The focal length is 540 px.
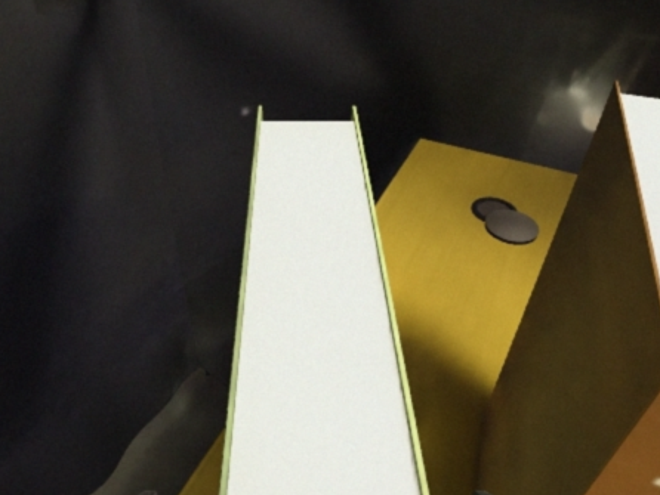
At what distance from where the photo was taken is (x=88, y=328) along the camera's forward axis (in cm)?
90.8

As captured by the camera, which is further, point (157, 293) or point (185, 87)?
point (157, 293)

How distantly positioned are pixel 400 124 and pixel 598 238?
0.579 metres

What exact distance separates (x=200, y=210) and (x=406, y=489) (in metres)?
0.889

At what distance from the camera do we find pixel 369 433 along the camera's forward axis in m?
0.115

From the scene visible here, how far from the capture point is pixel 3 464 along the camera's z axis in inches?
33.78

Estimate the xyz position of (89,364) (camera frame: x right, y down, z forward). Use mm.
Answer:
(-429, 208, 941)

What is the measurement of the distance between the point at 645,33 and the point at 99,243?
80.0 cm

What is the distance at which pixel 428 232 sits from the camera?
59.2 cm

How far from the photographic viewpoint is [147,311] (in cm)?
104.0

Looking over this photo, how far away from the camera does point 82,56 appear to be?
2.290 feet

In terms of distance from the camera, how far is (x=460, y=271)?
548 millimetres

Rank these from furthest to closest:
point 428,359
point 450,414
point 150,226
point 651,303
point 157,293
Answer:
point 157,293
point 150,226
point 428,359
point 450,414
point 651,303

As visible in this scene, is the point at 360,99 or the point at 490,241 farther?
the point at 360,99

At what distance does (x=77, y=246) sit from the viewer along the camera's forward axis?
817 millimetres

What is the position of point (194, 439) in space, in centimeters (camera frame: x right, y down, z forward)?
(-30.6, 43.2, 120.5)

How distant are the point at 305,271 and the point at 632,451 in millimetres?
100
